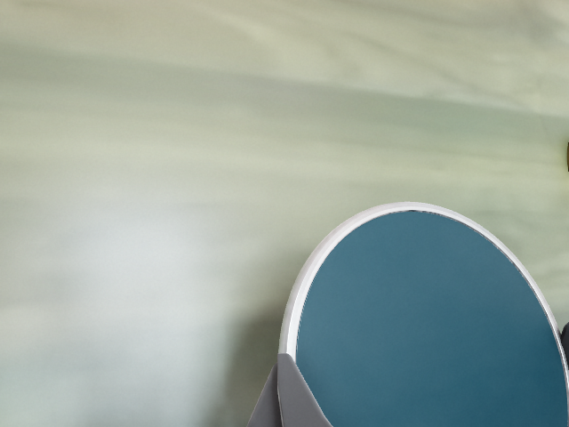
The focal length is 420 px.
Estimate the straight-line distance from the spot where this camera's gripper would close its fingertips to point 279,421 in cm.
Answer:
3.3

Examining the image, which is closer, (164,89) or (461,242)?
(461,242)

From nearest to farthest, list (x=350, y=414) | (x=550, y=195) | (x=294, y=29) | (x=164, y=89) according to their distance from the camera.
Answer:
(x=350, y=414) < (x=164, y=89) < (x=294, y=29) < (x=550, y=195)

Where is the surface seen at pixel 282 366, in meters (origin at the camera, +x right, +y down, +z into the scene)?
(-0.001, 0.035, 0.096)

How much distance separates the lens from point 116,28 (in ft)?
0.73

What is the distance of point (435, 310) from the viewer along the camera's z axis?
134 mm

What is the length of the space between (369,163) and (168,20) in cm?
13.9

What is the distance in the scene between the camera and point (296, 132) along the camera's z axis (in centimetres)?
23.9

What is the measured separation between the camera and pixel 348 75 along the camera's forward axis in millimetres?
266

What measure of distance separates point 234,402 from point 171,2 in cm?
21.3

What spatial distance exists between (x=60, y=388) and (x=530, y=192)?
294mm

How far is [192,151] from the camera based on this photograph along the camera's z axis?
0.702 feet

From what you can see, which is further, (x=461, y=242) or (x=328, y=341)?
(x=461, y=242)

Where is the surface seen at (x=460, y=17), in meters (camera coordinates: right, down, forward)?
(0.135, -0.150, 0.324)

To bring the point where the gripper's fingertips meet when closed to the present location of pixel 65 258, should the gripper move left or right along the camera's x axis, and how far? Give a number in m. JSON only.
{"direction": "left", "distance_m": 0.092}

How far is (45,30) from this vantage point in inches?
8.21

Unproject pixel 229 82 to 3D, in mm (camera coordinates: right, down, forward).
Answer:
(-30, -73, 235)

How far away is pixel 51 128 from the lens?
0.19m

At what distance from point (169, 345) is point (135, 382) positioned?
19 mm

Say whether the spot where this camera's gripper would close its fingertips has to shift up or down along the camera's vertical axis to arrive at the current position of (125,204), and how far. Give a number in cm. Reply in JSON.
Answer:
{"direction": "up", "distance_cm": 4.7}

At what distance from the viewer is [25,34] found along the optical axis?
204mm

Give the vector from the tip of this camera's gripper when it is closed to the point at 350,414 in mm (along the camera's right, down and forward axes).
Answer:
(18, 11, 3)

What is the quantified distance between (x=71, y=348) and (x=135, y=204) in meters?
0.07

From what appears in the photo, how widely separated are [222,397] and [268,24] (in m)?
0.21

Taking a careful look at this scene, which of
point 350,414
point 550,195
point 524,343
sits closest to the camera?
point 350,414

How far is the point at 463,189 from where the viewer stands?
0.27 m
